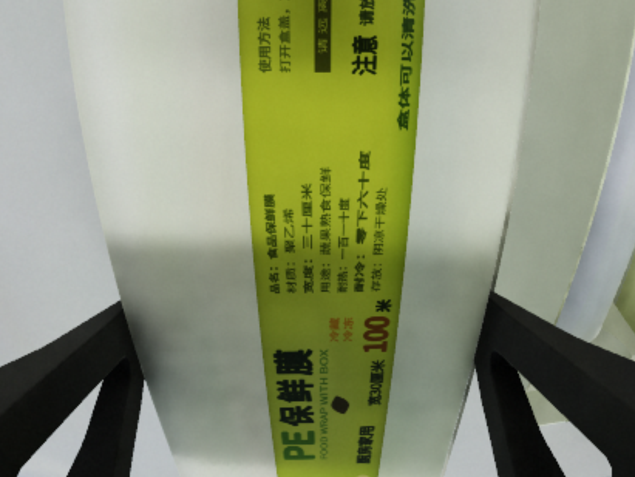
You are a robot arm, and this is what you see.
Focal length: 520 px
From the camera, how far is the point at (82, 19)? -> 7.1 centimeters
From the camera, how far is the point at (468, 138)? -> 8.3 centimeters
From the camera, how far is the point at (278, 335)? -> 10.6 centimeters
